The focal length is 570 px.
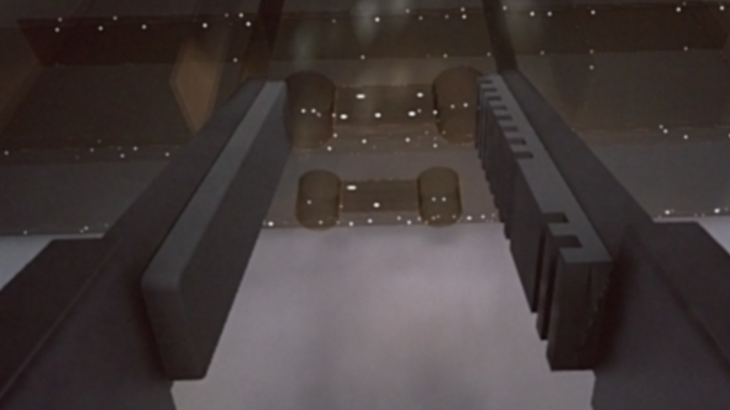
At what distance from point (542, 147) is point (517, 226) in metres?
0.010

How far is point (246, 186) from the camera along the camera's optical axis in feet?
0.222

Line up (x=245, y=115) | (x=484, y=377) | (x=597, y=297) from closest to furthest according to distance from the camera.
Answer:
1. (x=597, y=297)
2. (x=245, y=115)
3. (x=484, y=377)

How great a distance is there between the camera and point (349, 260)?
0.134m

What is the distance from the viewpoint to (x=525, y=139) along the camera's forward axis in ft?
0.219

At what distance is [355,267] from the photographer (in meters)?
0.132

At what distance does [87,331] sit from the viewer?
0.127ft

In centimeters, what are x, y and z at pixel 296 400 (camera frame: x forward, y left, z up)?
(11.3, 1.3, -3.8)

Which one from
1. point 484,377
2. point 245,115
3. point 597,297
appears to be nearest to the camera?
point 597,297

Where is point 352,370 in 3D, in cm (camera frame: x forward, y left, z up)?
(11.6, 0.2, -3.3)

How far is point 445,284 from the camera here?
0.419ft

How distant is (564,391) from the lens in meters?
0.110

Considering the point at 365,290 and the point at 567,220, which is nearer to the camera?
the point at 567,220

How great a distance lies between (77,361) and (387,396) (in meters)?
0.082

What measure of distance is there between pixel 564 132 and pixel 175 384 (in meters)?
0.091

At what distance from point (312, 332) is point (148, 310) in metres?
0.077

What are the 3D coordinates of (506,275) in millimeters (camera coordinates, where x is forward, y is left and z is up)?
(128, -32, -16)

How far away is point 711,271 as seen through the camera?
0.036m

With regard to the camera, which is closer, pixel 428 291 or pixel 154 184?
pixel 154 184

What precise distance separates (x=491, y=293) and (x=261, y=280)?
0.172 ft

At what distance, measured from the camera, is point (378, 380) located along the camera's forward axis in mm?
114

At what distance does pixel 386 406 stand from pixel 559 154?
0.068m
